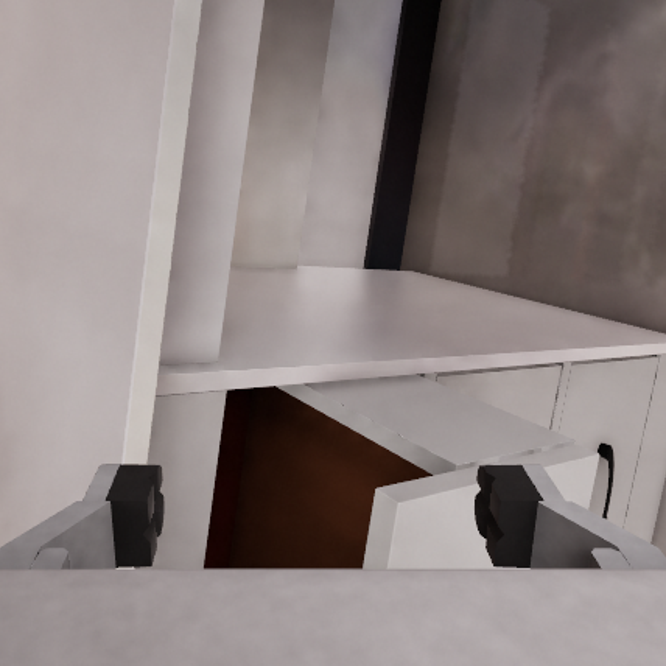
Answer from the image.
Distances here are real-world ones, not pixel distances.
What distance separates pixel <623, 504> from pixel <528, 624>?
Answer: 76.7 cm
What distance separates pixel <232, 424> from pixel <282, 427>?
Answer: 6.2 cm
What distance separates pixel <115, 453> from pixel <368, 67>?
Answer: 88.6 cm
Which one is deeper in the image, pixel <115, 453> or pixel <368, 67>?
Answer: Pixel <368, 67>
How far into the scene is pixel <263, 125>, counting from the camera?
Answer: 84.8 cm
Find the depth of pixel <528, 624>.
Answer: 10.9 cm
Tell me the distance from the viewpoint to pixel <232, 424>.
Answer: 67.5 cm
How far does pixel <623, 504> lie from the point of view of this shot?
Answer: 80.2 cm
